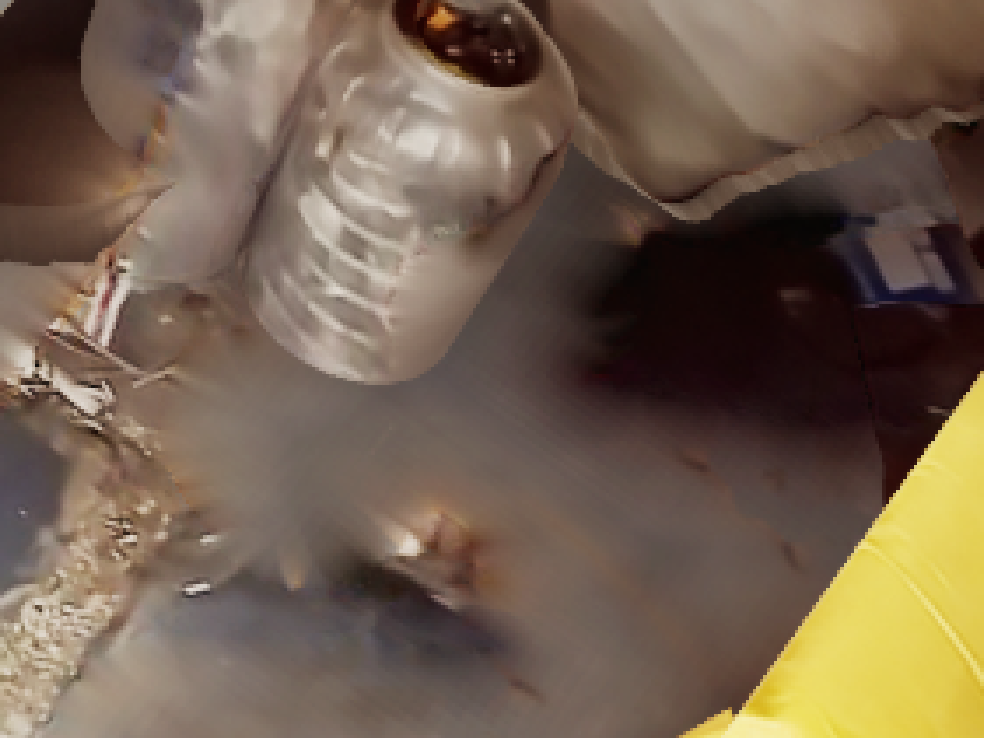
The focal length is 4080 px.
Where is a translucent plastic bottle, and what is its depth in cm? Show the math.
Position in the image: (432, 138)
Endpoints: (294, 121), (521, 234)
Span in pixels = sqrt((521 - 294)^2 + (234 - 121)^2) = 254 px
Actual span ≈ 18.5 cm
Distance = focal length * actual span / span in pixels = 4080 * 18.5 / 254 = 297.2 cm
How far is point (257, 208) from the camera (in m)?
3.106
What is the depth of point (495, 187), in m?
2.921
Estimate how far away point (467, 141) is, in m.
2.901
